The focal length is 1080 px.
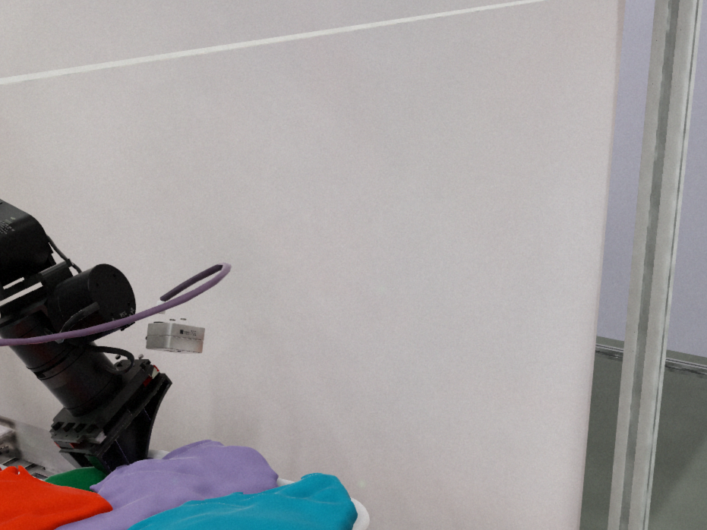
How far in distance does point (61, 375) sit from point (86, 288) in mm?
96

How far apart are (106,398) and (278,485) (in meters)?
0.169

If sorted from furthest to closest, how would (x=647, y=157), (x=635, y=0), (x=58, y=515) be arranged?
(x=635, y=0) → (x=647, y=157) → (x=58, y=515)

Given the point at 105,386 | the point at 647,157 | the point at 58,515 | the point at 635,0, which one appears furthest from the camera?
the point at 635,0

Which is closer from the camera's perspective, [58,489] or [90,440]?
[58,489]

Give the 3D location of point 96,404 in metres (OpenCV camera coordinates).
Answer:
(-0.225, 0.122, 0.946)

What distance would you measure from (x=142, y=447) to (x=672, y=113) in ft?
1.778

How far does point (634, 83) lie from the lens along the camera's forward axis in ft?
5.647

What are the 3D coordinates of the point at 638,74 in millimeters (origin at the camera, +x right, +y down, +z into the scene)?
(448, -299, 1715)

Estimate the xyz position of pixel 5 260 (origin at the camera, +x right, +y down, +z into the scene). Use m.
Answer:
(-0.287, -0.003, 0.897)

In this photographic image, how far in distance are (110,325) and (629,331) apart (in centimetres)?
43.4

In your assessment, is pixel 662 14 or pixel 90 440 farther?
pixel 90 440

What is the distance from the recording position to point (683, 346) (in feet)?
5.875

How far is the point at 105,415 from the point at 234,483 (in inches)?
5.12

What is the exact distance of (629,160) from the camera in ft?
5.767

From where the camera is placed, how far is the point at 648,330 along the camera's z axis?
3.011 feet

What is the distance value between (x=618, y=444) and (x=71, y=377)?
1.589 feet

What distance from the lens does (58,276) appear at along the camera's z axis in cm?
91.6

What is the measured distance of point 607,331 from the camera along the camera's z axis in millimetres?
1854

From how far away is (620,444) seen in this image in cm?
95.9

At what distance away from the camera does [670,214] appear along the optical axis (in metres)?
0.882

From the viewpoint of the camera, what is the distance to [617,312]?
1836 mm
